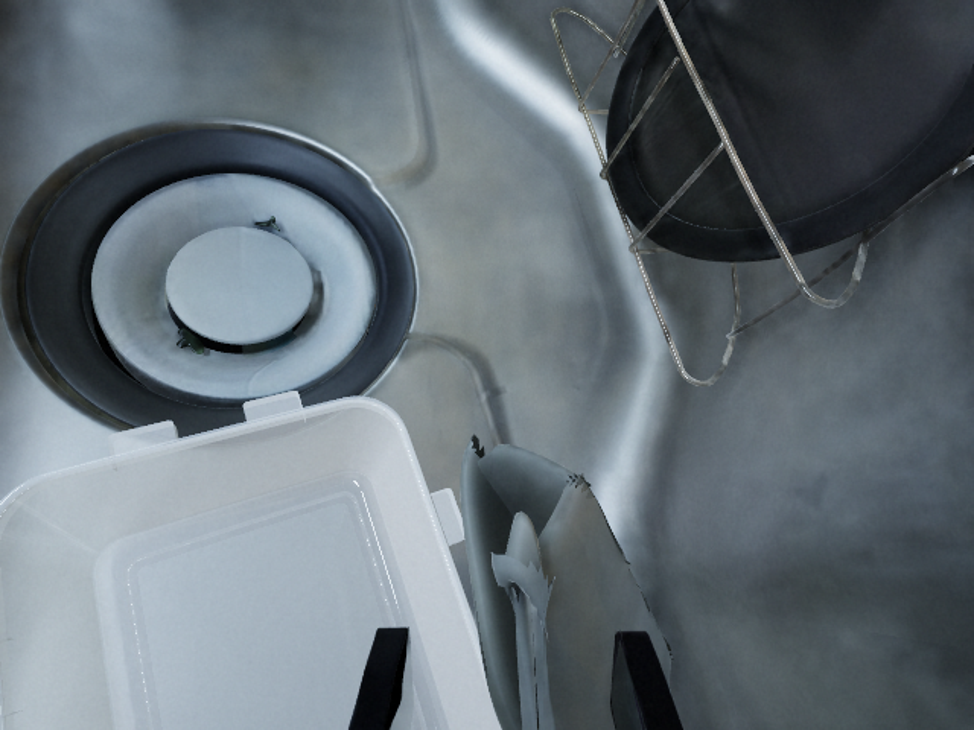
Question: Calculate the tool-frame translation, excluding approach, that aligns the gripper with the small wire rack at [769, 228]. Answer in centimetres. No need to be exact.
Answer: It's 10cm to the right and 9cm up in the gripper's frame.

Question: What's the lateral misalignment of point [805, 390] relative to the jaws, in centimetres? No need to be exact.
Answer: Around 12cm to the right.

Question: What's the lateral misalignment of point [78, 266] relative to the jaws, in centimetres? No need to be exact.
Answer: Around 21cm to the left.

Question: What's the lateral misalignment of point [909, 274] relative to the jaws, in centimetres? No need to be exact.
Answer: Around 14cm to the right.

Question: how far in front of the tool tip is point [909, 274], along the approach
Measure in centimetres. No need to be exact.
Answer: I'd say 10cm.

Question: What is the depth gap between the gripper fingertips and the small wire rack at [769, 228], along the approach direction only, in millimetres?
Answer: Something like 105mm.

